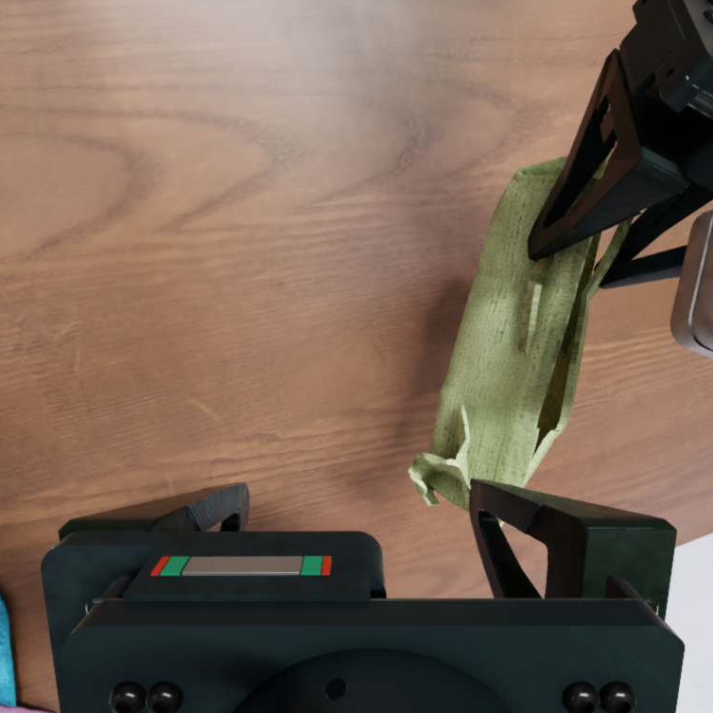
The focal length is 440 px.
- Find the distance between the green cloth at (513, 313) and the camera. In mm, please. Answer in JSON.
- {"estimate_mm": 229}
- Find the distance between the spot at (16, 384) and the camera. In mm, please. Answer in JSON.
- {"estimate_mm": 324}
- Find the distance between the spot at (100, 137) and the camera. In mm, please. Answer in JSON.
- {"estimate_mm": 288}
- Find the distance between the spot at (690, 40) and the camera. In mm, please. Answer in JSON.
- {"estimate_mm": 122}
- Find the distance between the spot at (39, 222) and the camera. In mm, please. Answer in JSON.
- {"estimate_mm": 295}
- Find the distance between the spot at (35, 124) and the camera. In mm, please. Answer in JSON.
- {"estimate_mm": 277}
